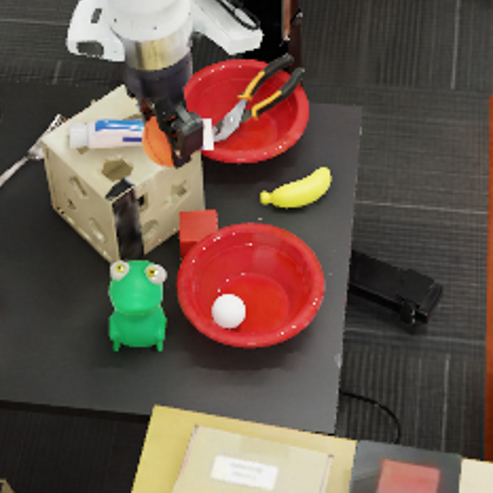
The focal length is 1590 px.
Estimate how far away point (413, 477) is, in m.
1.695
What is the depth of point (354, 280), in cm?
277.1
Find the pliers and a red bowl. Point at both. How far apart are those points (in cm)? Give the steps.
Pliers: at (233, 117), depth ≈ 210.1 cm
Red bowl: at (246, 265), depth ≈ 196.8 cm
Gap across the image ≈ 18.3 cm
Depth gap = 210.1 - 196.8 = 13.3 cm
Total distance = √(gap across the image² + depth gap²) = √(18.3² + 13.3²) = 22.6 cm
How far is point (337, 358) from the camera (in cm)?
188.6
